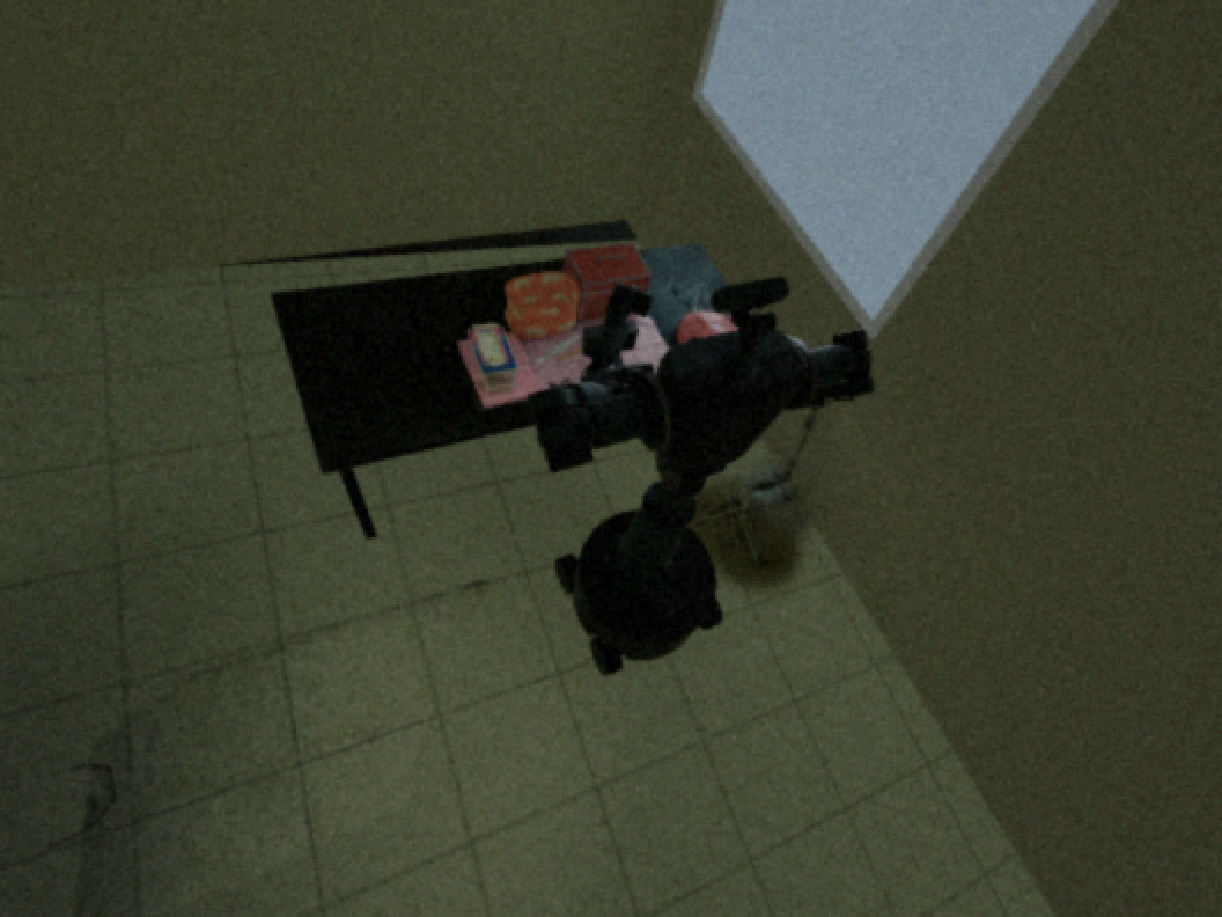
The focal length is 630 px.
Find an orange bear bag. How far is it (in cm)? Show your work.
Location: (540, 297)
Opposite edges: (507, 309), (578, 299)
Size in the image = √((578 − 507)² + (309 − 299)²) = 72 px
True size ≈ 22.6 cm
Depth = focal length × true size / size in the image = 630 × 22.6 / 72 = 197.8 cm
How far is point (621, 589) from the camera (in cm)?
209.4
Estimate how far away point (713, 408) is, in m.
1.249
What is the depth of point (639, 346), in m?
2.012
